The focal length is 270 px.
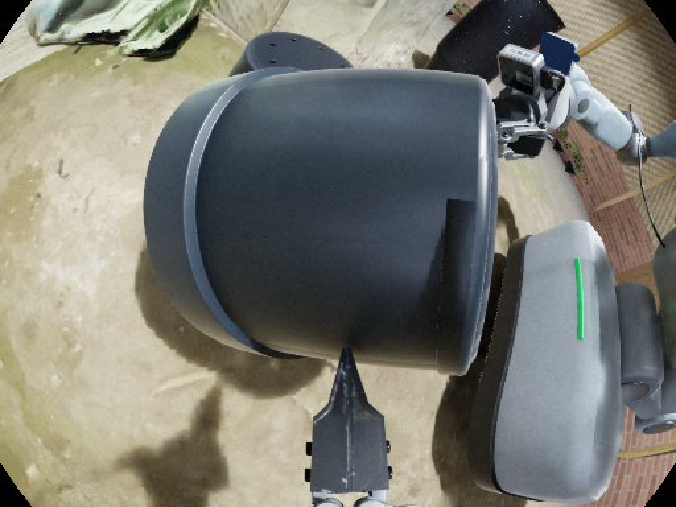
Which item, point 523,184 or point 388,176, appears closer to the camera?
point 388,176

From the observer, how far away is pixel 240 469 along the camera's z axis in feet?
0.77

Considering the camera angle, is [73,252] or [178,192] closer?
[178,192]

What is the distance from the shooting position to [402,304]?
3.39 inches

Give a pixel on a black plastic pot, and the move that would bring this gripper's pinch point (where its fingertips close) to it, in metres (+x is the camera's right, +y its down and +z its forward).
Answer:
[296, 250], offset (-0.018, -0.040, -0.020)

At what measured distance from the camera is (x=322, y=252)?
0.09 meters

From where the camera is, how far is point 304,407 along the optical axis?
299mm

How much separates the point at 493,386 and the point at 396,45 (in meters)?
0.73

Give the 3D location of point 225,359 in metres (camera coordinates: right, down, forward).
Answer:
(-0.127, 0.119, 0.273)

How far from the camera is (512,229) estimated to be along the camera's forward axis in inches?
30.06

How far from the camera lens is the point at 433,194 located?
0.07 meters

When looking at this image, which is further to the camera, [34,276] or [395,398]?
[395,398]

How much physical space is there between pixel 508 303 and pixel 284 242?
1.547ft

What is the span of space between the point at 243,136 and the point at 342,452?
4.75 inches

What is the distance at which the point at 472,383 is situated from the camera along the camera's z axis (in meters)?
0.46

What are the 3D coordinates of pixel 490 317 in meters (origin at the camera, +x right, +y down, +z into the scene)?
(0.349, 0.147, 0.549)

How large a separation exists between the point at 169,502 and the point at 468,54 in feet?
3.75

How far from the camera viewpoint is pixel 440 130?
0.240 feet
